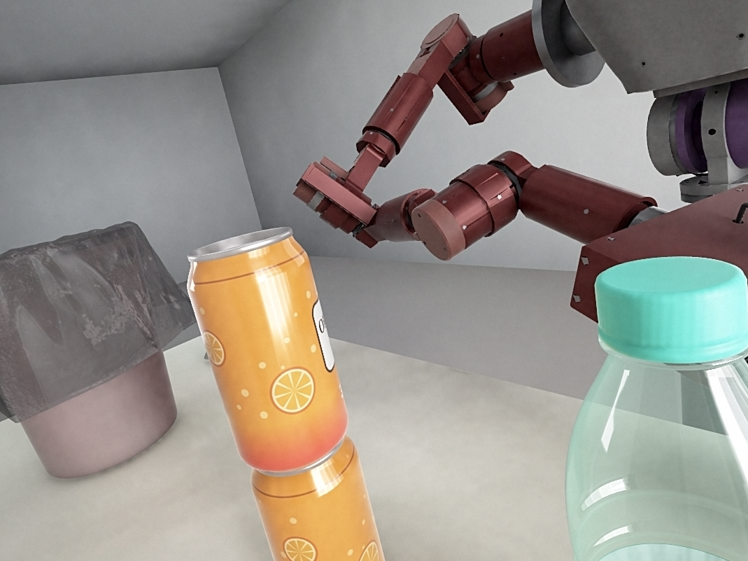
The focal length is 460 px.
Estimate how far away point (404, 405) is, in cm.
50.4
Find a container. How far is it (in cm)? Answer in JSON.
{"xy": [38, 334], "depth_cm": 45.3}
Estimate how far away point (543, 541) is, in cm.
30.3
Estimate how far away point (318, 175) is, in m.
0.690
